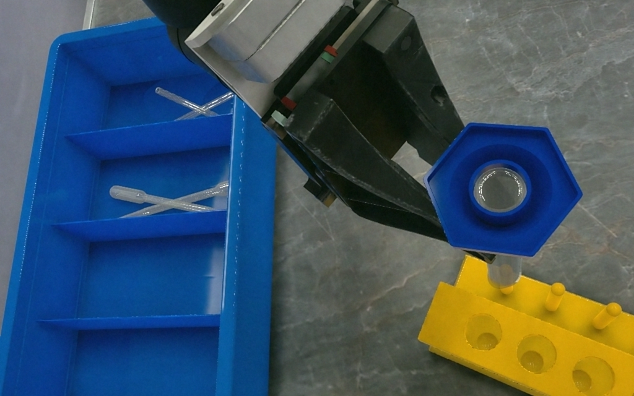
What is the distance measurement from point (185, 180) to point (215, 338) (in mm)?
150

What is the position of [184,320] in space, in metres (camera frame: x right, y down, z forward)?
(-0.104, 0.096, 0.475)

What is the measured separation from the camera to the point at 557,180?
230 millimetres

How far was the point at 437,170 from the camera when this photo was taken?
0.802 ft

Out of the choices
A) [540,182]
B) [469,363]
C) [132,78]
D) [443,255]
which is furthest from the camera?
[132,78]

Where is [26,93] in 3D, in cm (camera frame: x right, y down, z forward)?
(-30.4, -10.9, 63.5)

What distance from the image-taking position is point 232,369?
0.411 m

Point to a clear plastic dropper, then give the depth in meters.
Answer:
(122,193), 0.564 meters

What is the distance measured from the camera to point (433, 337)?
0.372 metres

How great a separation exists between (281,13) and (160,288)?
38.9 centimetres

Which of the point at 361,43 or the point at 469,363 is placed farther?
the point at 469,363

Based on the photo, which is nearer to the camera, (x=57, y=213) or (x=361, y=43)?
(x=361, y=43)

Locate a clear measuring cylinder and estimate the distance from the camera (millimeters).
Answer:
(475, 179), 239 millimeters

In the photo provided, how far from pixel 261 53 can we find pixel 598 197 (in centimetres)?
34.9

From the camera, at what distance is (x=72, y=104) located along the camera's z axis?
56.4cm

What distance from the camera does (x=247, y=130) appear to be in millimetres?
494

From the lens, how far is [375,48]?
0.248 metres

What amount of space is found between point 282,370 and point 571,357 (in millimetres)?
228

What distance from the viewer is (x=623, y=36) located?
0.489 m
